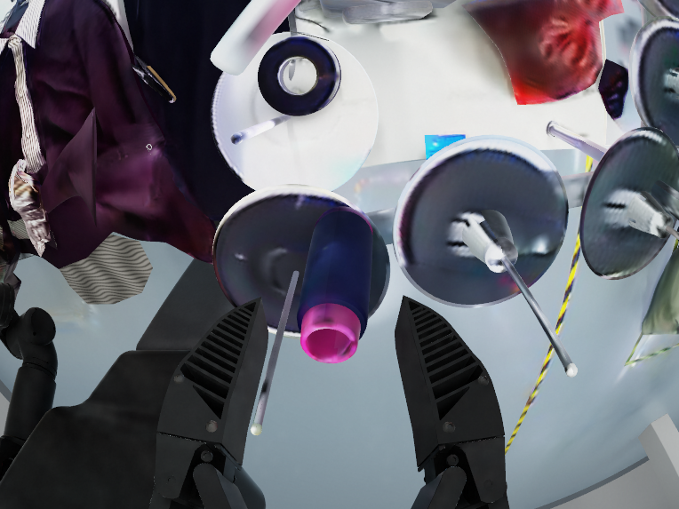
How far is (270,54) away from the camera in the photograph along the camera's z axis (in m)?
0.28

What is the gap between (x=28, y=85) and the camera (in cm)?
35.1

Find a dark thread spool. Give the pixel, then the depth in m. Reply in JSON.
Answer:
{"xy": [332, 307], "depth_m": 0.125}

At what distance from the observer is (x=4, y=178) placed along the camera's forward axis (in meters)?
0.42

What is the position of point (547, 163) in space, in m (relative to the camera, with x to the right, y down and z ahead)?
(0.136, -0.059, 0.175)

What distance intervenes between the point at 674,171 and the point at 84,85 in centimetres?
74.9

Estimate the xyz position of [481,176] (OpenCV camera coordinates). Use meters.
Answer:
(0.089, -0.049, 0.186)

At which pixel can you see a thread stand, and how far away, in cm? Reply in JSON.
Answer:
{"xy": [465, 245], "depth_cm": 21.1}

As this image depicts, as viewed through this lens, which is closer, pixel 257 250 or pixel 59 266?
pixel 257 250

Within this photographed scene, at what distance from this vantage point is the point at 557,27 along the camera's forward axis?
24.9cm

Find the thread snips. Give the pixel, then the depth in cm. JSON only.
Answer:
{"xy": [157, 78], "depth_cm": 36.8}

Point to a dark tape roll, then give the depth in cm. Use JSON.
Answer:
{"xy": [323, 88], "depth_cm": 29.5}

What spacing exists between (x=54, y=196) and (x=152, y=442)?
46.3 cm

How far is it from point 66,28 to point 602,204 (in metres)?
0.74

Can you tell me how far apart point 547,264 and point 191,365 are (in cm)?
23.9

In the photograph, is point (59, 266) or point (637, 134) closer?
point (637, 134)

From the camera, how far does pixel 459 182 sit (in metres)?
0.19

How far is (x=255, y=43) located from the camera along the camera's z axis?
0.05 metres

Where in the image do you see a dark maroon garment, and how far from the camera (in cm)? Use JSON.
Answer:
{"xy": [59, 181], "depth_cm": 39.3}

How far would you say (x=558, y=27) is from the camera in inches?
9.74

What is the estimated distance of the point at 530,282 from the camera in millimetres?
221

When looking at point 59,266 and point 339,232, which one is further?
point 59,266
